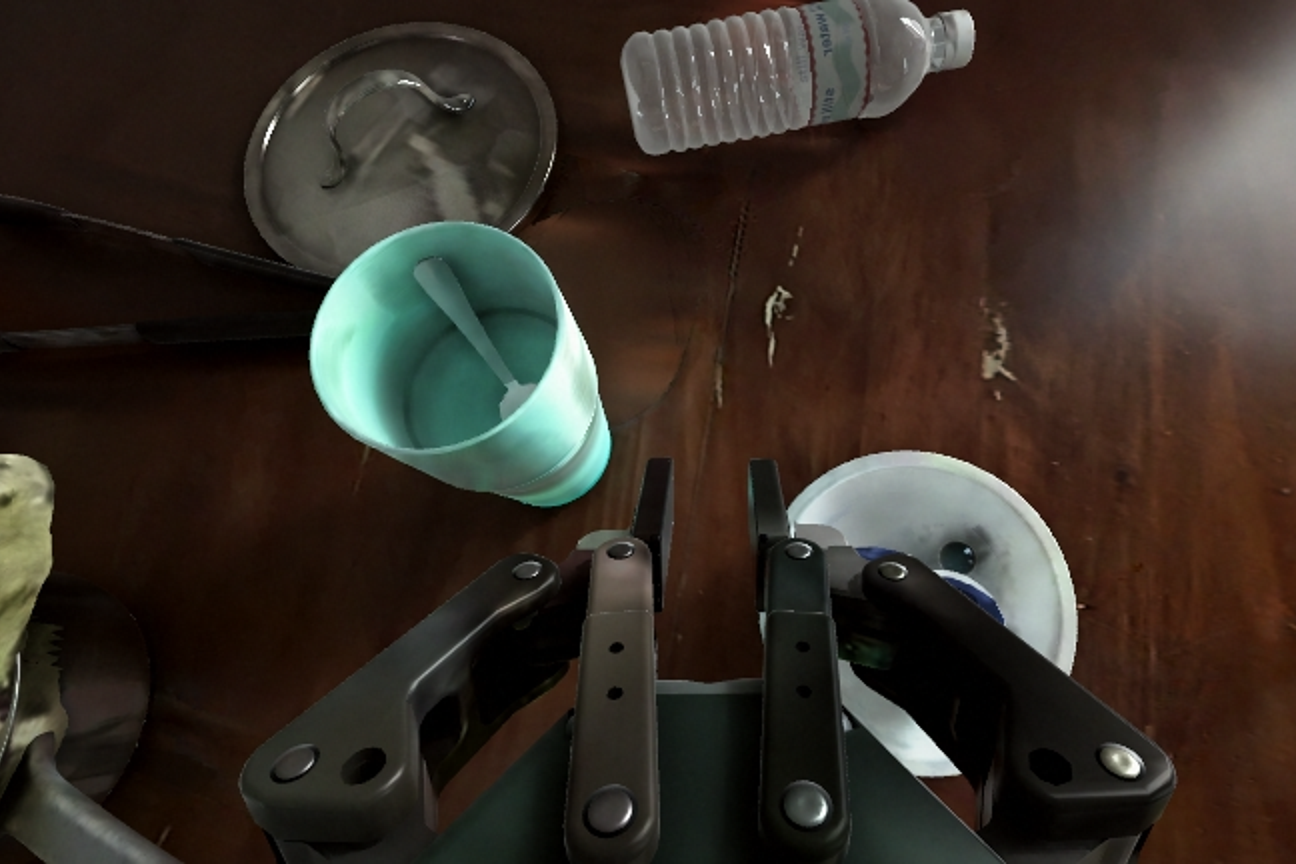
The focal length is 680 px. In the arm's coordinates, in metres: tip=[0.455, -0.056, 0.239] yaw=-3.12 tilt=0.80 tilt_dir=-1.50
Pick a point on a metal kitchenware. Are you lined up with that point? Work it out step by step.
Metal kitchenware: at (103, 713)
Where the gripper would land, going straight down: (728, 563)
Error right in the image ≈ -0.276 m
Error up in the image ≈ -0.068 m
Image right, in the arm's axes = (cos(yaw), sin(yaw)) = (cos(-3.12), sin(-3.12)) = (-1.000, -0.022)
Image up, in the arm's axes = (-sin(yaw), cos(yaw)) = (0.022, -1.000)
Move = error right × image right + error up × image up = -0.276 × (-1.000, -0.022) + (-0.068) × (0.022, -1.000) = (0.275, 0.074) m
New position = tip + move = (0.455, -0.056) + (0.275, 0.074) = (0.730, 0.018) m
Distance to move = √(0.275² + 0.074²) = 0.285 m
Lined up (within 0.02 m)? 0.285 ≥ 0.02, so no
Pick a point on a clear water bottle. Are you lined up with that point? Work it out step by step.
Clear water bottle: at (881, 49)
Where the gripper would land, going straight down: (728, 563)
Error right in the image ≈ 0.084 m
Error up in the image ≈ 0.264 m
Image right, in the arm's axes = (cos(yaw), sin(yaw)) = (cos(-3.12), sin(-3.12)) = (-1.000, -0.022)
Image up, in the arm's axes = (-sin(yaw), cos(yaw)) = (0.022, -1.000)
Move = error right × image right + error up × image up = 0.084 × (-1.000, -0.022) + 0.264 × (0.022, -1.000) = (-0.078, -0.266) m
New position = tip + move = (0.455, -0.056) + (-0.078, -0.266) = (0.377, -0.322) m
Distance to move = √((-0.078)² + (-0.266)²) = 0.277 m
Lined up (within 0.02 m)? 0.277 ≥ 0.02, so no
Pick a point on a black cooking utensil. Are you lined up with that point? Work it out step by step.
Black cooking utensil: at (217, 329)
Where the gripper would land, going straight down: (728, 563)
Error right in the image ≈ -0.276 m
Error up in the image ≈ 0.124 m
Image right, in the arm's axes = (cos(yaw), sin(yaw)) = (cos(-3.12), sin(-3.12)) = (-1.000, -0.022)
Image up, in the arm's axes = (-sin(yaw), cos(yaw)) = (0.022, -1.000)
Move = error right × image right + error up × image up = -0.276 × (-1.000, -0.022) + 0.124 × (0.022, -1.000) = (0.279, -0.118) m
New position = tip + move = (0.455, -0.056) + (0.279, -0.118) = (0.734, -0.174) m
Distance to move = √(0.279² + (-0.118)²) = 0.303 m
Lined up (within 0.02 m)? 0.303 ≥ 0.02, so no
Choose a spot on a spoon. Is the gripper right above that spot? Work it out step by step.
Spoon: at (431, 273)
Where the gripper would land, going straight down: (728, 563)
Error right in the image ≈ -0.108 m
Error up in the image ≈ 0.093 m
Image right, in the arm's axes = (cos(yaw), sin(yaw)) = (cos(-3.12), sin(-3.12)) = (-1.000, -0.022)
Image up, in the arm's axes = (-sin(yaw), cos(yaw)) = (0.022, -1.000)
Move = error right × image right + error up × image up = -0.108 × (-1.000, -0.022) + 0.093 × (0.022, -1.000) = (0.110, -0.091) m
New position = tip + move = (0.455, -0.056) + (0.110, -0.091) = (0.565, -0.147) m
Distance to move = √(0.110² + (-0.091)²) = 0.143 m
Lined up (within 0.02 m)? 0.143 ≥ 0.02, so no
